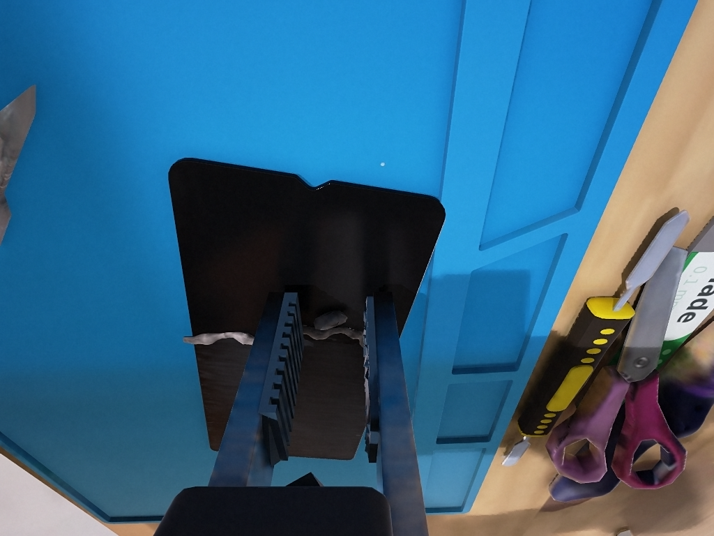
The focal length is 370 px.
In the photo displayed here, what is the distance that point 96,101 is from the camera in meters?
0.089

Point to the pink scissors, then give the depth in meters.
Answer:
[639, 345], 0.141 meters

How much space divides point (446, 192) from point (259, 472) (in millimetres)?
83

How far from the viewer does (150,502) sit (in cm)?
24.9

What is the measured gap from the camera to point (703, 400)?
0.152 m

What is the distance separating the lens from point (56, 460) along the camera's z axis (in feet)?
0.683

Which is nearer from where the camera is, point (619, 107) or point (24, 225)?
point (619, 107)

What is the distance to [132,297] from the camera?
0.130 m

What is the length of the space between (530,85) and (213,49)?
0.242ft

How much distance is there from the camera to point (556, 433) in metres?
0.175

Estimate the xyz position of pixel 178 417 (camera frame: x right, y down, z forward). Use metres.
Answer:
(-0.087, 0.073, 0.181)

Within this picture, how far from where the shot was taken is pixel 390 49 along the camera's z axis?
0.274 ft

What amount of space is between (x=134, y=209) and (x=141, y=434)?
0.458 ft

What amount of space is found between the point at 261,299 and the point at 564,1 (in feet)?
0.370

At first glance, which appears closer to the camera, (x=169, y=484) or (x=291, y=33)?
(x=291, y=33)

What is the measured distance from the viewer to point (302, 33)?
0.266ft

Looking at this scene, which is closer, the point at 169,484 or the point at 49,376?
the point at 49,376

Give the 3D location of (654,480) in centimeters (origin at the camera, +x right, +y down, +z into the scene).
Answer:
(13.8, 9.9, 17.3)
